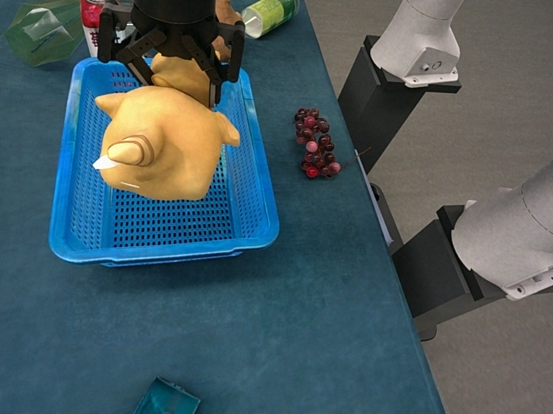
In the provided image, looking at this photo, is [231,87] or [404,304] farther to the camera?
[231,87]

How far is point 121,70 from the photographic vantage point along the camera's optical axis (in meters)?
0.560

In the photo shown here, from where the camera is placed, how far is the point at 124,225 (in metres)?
0.520

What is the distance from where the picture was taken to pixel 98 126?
0.554m

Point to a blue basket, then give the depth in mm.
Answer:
(72, 249), 388 mm

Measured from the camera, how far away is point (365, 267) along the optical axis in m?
0.572

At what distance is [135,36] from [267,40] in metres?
0.532

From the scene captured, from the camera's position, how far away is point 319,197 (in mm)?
627

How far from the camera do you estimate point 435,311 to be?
693 mm

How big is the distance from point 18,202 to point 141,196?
0.548 ft

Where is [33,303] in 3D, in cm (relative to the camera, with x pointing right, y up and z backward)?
(-30.6, -12.2, -44.9)

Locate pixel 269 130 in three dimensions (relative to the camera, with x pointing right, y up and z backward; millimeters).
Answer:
(-13, 147, -684)

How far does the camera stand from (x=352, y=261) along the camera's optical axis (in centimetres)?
57.3

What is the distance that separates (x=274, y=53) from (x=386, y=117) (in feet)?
1.116

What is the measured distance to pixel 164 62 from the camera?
40.9 centimetres

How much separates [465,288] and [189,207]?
47.3 centimetres

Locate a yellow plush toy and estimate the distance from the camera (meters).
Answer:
(154, 162), 0.354 meters

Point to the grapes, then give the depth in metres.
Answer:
(304,132), 0.613 metres

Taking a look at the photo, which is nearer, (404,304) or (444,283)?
(404,304)
